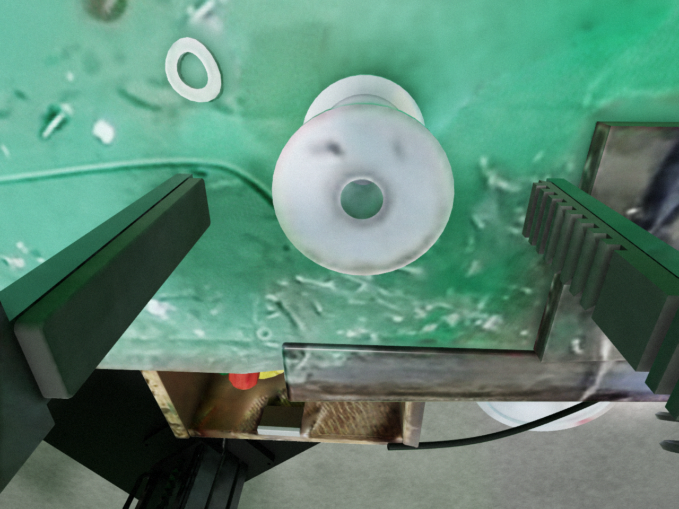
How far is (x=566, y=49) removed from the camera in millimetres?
128

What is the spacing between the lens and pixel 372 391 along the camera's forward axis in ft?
0.636

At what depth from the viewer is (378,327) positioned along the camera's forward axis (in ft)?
0.593

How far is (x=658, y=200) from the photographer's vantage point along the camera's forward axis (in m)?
0.139

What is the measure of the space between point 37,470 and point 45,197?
5.552 feet

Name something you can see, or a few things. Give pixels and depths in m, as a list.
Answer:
- white ring (194, 44): 0.129 m
- white spool (381, 218): 0.098 m

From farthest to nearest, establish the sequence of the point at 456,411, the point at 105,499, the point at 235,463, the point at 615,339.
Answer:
1. the point at 105,499
2. the point at 456,411
3. the point at 235,463
4. the point at 615,339

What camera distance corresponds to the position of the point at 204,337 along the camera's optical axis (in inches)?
7.39

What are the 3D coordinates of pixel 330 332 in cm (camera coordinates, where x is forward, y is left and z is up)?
(18.3, 0.4, -3.4)

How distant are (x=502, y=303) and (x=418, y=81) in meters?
0.094

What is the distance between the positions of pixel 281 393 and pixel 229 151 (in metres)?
0.327

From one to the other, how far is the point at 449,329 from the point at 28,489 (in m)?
1.858

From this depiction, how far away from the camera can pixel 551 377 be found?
0.606ft

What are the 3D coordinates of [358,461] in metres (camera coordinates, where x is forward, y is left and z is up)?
(1.293, -0.058, -0.639)

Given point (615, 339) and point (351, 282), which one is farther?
point (351, 282)

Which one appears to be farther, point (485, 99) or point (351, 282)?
point (351, 282)

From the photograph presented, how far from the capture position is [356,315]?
178mm

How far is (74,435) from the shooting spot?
0.786 m
